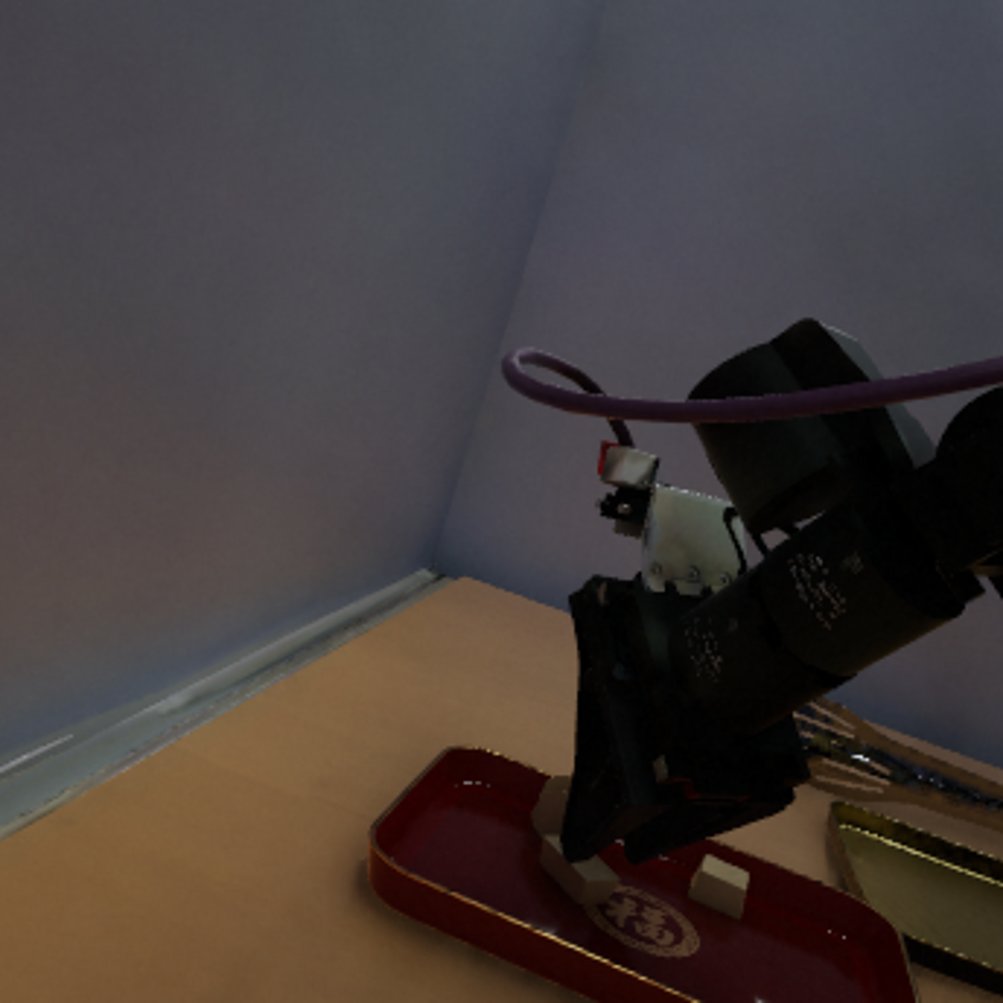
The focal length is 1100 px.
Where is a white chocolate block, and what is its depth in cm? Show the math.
Pixel: (590, 873)
Endpoints: (545, 836), (609, 900)
Size in pixels = √((609 - 545)² + (900 - 836)²) = 91 px
True size ≈ 4.0 cm
Depth = focal length · true size / size in pixels = 1100 · 4.0 / 91 = 48.4 cm
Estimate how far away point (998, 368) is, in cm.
25.8
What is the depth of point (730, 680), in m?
0.431
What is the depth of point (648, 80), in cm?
108.0
